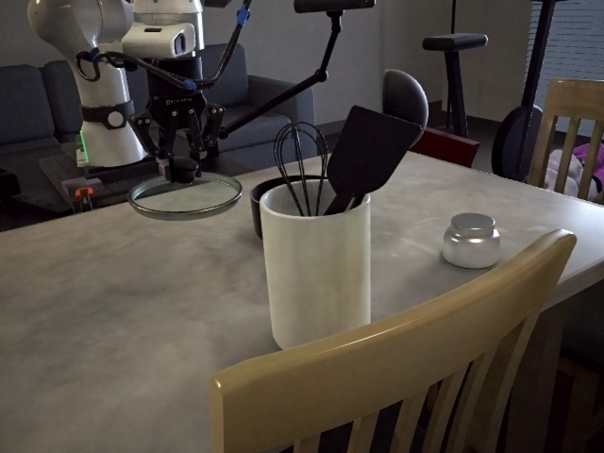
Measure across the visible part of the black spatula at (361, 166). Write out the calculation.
Physical span ≈ 6.3 cm
Opposite edges: (331, 153), (389, 178)
Span in the image = √((389 − 331)² + (178 − 153)²) = 63 px
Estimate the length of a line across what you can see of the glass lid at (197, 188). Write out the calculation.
Physical span ≈ 16.5 cm
Opposite edges: (131, 188), (242, 188)
Span in the image = 242 − 131 = 111 px
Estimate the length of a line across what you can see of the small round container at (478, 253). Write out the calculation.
Physical span ≈ 8.0 cm
Opposite edges: (443, 246), (499, 250)
Span in the image = √((499 − 443)² + (250 − 246)²) = 56 px
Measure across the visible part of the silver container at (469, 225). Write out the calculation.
Physical span ≈ 6.1 cm
Opposite edges: (451, 225), (494, 225)
Span in the image = 494 − 451 = 43 px
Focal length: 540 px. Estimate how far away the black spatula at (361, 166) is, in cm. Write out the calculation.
Depth = focal length × physical span ÷ span in the image = 540 × 6.3 ÷ 63 = 54.0 cm
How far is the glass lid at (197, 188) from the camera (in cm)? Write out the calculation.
Depth = focal length × physical span ÷ span in the image = 540 × 16.5 ÷ 111 = 80.3 cm
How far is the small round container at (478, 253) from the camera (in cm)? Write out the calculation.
Depth = focal length × physical span ÷ span in the image = 540 × 8.0 ÷ 56 = 77.1 cm
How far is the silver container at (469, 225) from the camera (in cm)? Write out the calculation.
Depth = focal length × physical span ÷ span in the image = 540 × 6.1 ÷ 43 = 76.6 cm
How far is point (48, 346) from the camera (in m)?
0.672
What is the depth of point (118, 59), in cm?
74.4
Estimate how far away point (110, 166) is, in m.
1.266
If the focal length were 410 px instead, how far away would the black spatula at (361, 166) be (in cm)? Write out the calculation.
Depth = focal length × physical span ÷ span in the image = 410 × 6.3 ÷ 63 = 41.0 cm
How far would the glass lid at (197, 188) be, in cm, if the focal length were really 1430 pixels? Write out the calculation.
Depth = focal length × physical span ÷ span in the image = 1430 × 16.5 ÷ 111 = 212.6 cm
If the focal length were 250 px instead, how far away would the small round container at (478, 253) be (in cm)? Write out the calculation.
Depth = focal length × physical span ÷ span in the image = 250 × 8.0 ÷ 56 = 35.7 cm
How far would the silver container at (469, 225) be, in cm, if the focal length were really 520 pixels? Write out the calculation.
Depth = focal length × physical span ÷ span in the image = 520 × 6.1 ÷ 43 = 73.8 cm
